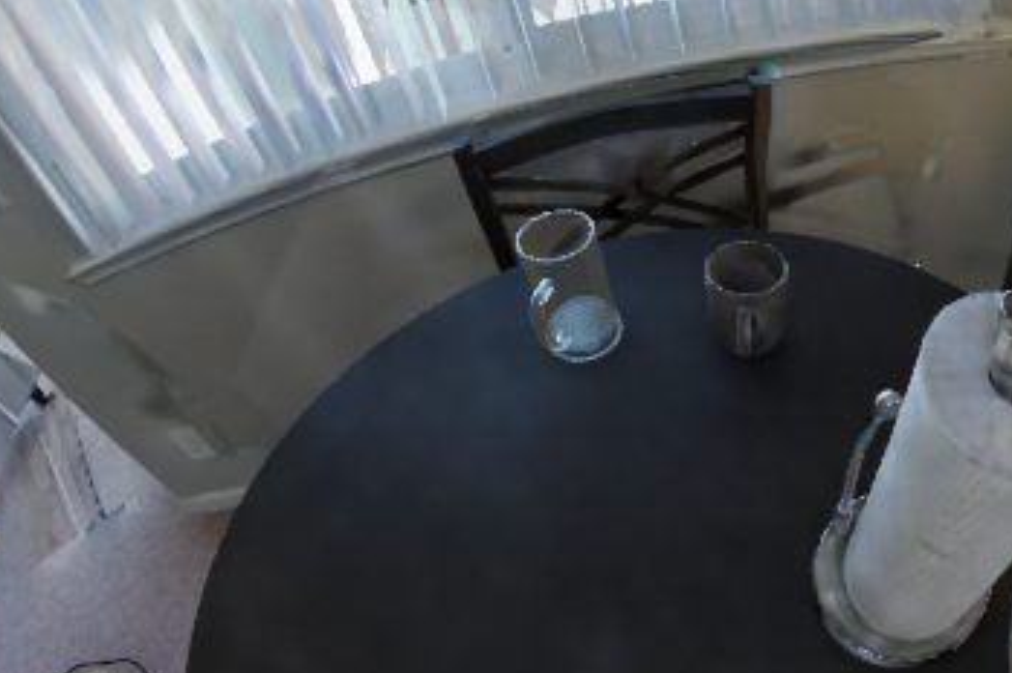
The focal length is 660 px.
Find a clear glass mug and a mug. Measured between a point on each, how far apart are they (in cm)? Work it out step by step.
Clear glass mug: at (566, 294), depth ~ 70.1 cm
Mug: at (752, 297), depth ~ 63.9 cm
Offset in the image plane ~ 18.4 cm
Depth offset = 70.1 - 63.9 = 6.2 cm
Distance = sqrt(offset in the image plane**2 + depth offset**2) = sqrt(18.4**2 + 6.2**2) = 19.4 cm
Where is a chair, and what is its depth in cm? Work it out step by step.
Position in the image: (479, 187)
Opposite edges: (473, 211), (767, 150)
Size in the image = sqrt((767 - 473)**2 + (211 - 150)**2) = 300 px
Physical size ~ 45.2 cm
Distance = focal length * physical size / size in the image = 660 * 45.2 / 300 = 99.4 cm
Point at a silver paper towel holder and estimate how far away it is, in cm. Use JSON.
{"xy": [874, 645], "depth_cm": 48.1}
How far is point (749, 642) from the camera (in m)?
0.52
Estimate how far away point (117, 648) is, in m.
1.48
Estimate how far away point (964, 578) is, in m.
0.36
